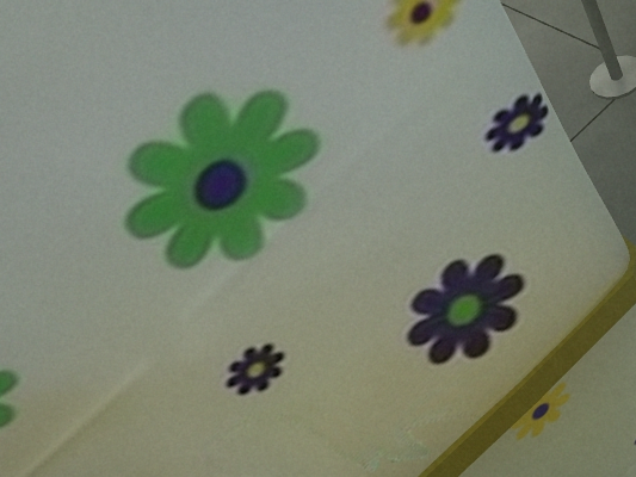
[INFO] the spot at pixel 628,221 depth from viewpoint (cm): 130
[INFO] est. distance the spot at pixel 562,16 to the spot at pixel 604,163 (cm): 41
[INFO] viewer distance to the spot at pixel 604,163 (cm): 138
